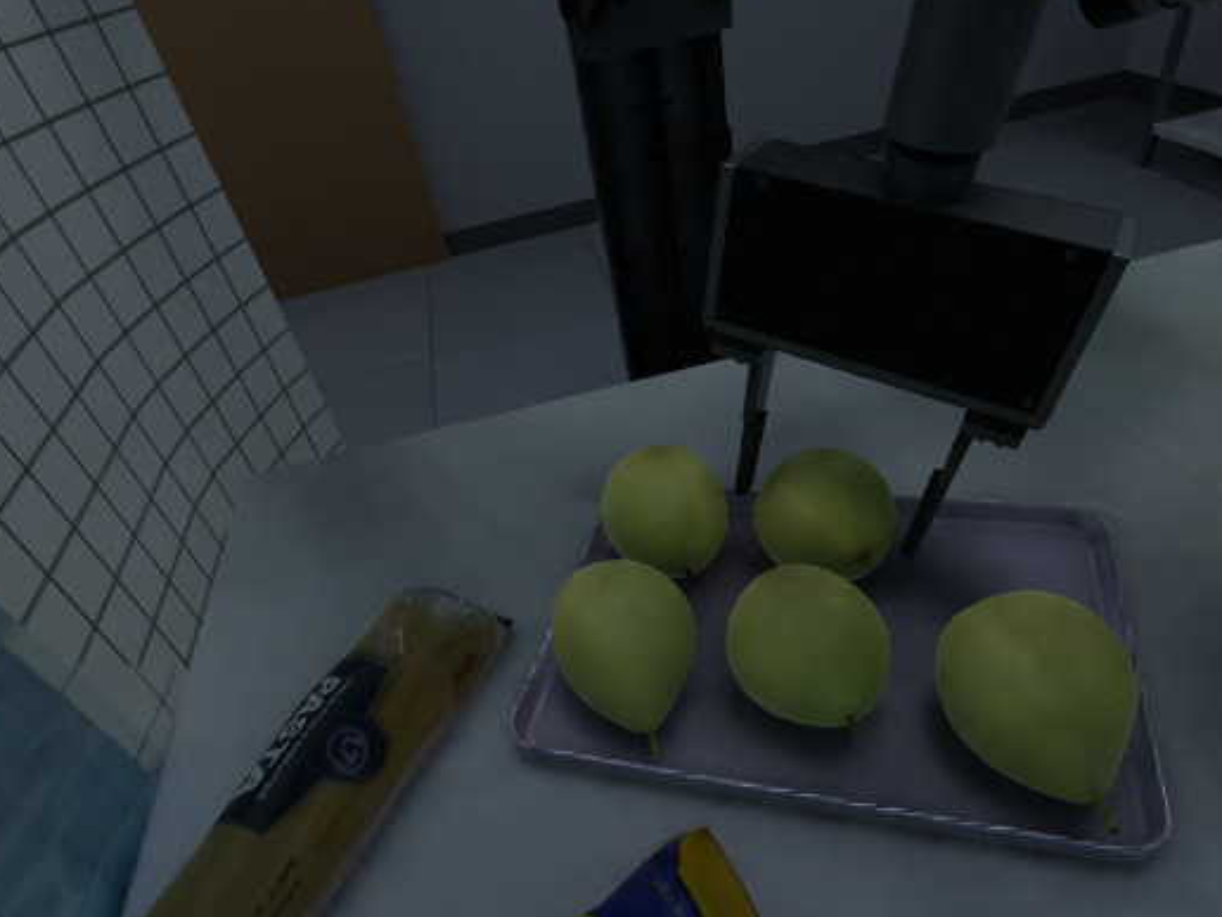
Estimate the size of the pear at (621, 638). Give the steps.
Physical size: about 7.6 cm
Edge pixels: (597, 710), (646, 565)
Apparent size = sqrt((646 - 597)^2 + (710 - 565)^2) = 153 px
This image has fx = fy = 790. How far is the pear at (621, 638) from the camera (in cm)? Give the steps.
Depth = focal length * physical size / apparent size = 790 * 7.6 / 153 = 39.2 cm
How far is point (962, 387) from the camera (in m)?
0.34
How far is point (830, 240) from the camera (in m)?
0.33
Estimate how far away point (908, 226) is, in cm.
31.3
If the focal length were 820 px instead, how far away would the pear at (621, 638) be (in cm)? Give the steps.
Depth = focal length * physical size / apparent size = 820 * 7.6 / 153 = 40.7 cm
